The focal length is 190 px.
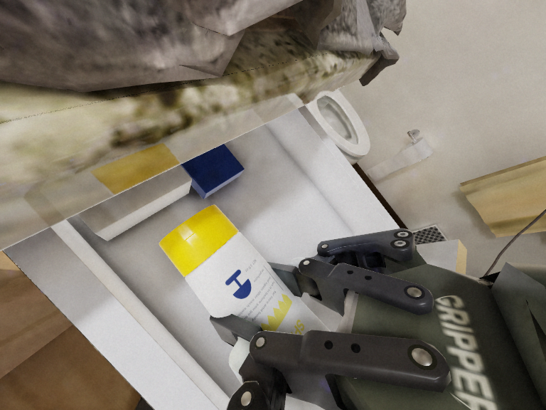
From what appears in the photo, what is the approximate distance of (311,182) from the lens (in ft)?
0.83

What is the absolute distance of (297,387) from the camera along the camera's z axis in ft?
0.25

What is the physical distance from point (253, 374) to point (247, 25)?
127 mm

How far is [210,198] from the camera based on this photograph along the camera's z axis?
180 millimetres

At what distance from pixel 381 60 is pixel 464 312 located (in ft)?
0.80

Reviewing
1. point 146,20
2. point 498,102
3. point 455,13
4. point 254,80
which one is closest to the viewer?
point 146,20

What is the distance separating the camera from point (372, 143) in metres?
1.30

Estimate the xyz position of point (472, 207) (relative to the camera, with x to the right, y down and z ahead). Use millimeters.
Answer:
(1215, 15, 1145)

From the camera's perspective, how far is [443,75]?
92.2cm

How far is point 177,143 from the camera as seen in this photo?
6.9 centimetres

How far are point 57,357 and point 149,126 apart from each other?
0.90m

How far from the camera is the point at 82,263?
0.293 ft

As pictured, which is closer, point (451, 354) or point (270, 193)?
point (451, 354)

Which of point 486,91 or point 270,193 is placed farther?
point 486,91

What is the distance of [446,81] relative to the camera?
928 mm

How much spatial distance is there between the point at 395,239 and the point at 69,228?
0.661ft

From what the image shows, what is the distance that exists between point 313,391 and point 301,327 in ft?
0.16

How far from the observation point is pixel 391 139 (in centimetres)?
121.1

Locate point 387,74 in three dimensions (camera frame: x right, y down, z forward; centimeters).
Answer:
(64.0, -72.8, 104.8)

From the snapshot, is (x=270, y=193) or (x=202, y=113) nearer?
(x=202, y=113)

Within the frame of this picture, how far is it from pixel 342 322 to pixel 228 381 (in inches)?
4.71

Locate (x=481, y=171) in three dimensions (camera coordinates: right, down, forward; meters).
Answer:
(1.142, -0.185, 1.029)

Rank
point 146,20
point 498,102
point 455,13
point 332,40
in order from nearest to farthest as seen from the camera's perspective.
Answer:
1. point 146,20
2. point 332,40
3. point 455,13
4. point 498,102
